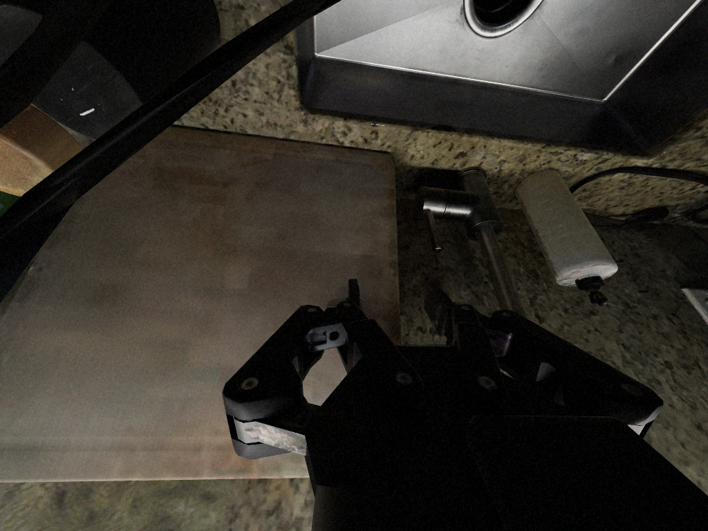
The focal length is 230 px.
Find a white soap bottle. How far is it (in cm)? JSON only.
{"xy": [569, 259], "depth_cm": 29.8}
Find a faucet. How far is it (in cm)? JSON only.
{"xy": [424, 207], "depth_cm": 33.0}
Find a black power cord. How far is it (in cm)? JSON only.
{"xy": [599, 174], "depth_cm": 36.5}
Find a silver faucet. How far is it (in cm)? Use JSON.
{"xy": [504, 287], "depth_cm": 28.1}
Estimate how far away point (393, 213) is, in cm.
30.3
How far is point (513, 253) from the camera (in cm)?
38.6
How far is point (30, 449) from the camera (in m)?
0.184
